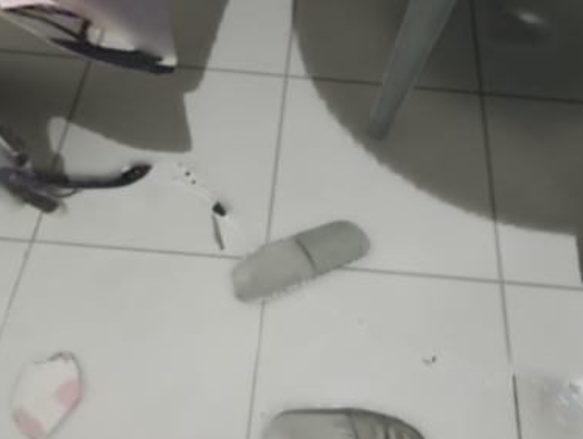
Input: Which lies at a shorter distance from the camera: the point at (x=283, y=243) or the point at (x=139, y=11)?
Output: the point at (x=139, y=11)
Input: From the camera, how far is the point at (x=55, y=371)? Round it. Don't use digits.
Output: sixty-three centimetres
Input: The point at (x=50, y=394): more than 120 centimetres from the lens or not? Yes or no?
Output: no
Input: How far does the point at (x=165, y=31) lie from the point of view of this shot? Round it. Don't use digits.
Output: forty-eight centimetres
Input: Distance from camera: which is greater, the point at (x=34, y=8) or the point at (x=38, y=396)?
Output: the point at (x=38, y=396)
